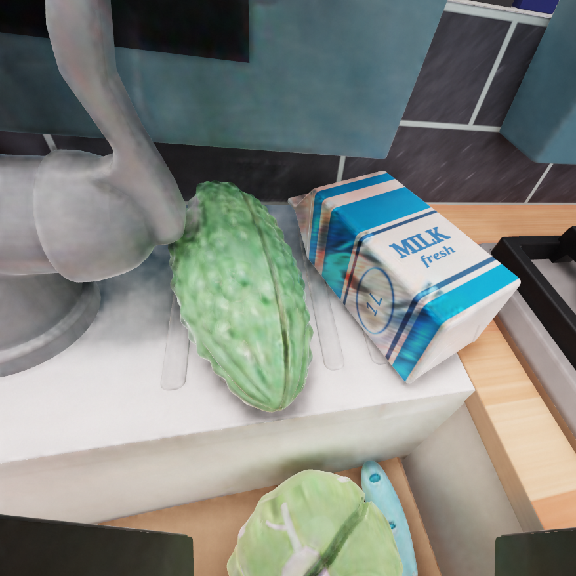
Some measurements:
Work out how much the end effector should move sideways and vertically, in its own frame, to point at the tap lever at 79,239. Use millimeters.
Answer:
66 mm to the left and 77 mm up
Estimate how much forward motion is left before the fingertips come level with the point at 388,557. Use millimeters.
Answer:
31 mm
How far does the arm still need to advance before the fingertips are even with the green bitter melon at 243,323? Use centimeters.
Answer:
1.1 cm
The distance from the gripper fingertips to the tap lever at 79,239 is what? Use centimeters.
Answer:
10.1 cm
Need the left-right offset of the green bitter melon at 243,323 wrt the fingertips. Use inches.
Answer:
1.1 in to the left
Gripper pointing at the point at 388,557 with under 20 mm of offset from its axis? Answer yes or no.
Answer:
no
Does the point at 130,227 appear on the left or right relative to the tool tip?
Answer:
left
